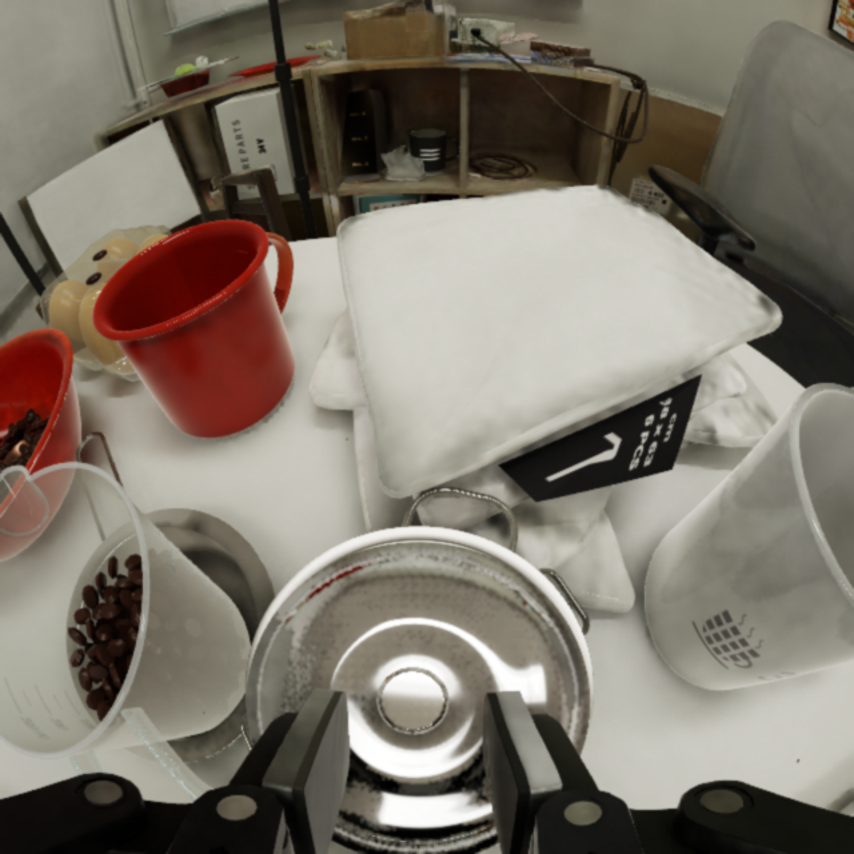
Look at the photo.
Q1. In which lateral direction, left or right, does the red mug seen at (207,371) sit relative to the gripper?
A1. left

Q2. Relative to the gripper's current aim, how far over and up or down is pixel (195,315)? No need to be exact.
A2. 8cm to the left and 11cm up

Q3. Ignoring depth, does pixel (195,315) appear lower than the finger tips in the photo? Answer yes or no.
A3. no

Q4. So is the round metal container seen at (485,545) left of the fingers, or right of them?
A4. right

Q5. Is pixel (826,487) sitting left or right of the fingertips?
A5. right

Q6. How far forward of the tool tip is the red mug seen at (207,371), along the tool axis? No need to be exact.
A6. about 8cm

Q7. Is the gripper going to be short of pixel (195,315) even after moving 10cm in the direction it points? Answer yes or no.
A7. no

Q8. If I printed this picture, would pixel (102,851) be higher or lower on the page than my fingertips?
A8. lower

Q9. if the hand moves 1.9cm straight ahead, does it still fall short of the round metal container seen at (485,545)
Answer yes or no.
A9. yes

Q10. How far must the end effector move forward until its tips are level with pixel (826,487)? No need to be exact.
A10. about 3cm

